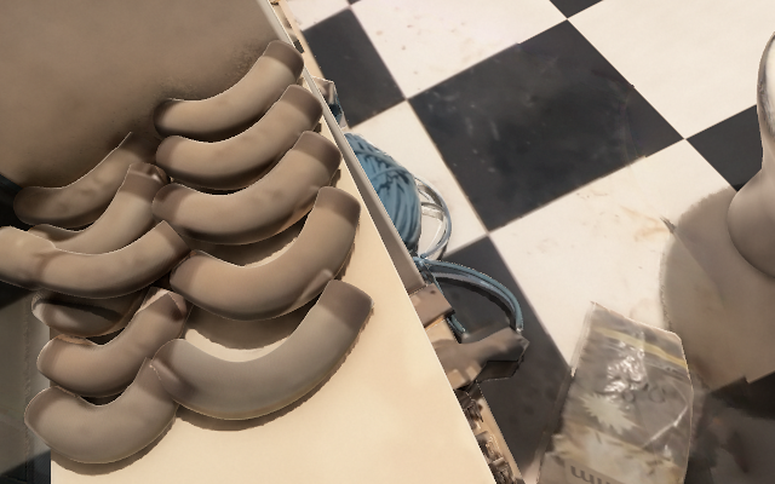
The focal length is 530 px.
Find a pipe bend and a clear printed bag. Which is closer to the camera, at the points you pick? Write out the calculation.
Pipe bend: at (246, 384), depth ≈ 33.3 cm
Clear printed bag: at (625, 432), depth ≈ 77.1 cm
Compare the depths: 33.3 < 77.1
Closer: pipe bend
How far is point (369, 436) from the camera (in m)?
0.324
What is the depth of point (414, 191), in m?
1.045
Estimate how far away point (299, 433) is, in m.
0.338
